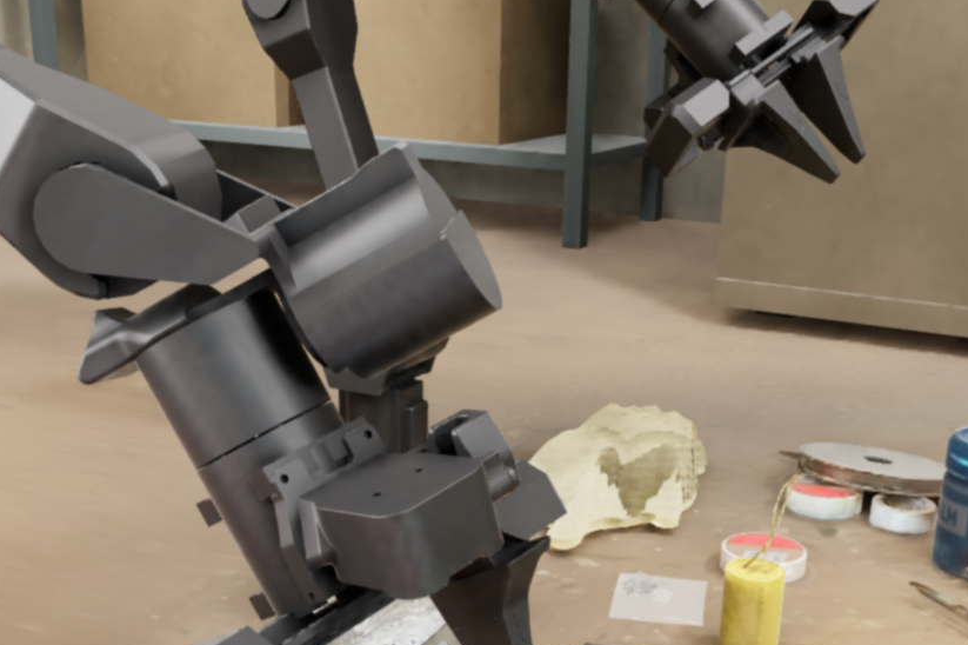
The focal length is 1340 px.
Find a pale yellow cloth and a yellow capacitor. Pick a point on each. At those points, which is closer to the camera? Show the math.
Pale yellow cloth: pixel (620, 456), depth: about 105.1 cm
Yellow capacitor: pixel (753, 593), depth: about 78.9 cm
Depths: 78.9 < 105.1
Closer to the camera: yellow capacitor
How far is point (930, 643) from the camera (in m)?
0.843
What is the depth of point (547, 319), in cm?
167.2
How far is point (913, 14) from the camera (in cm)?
146.5
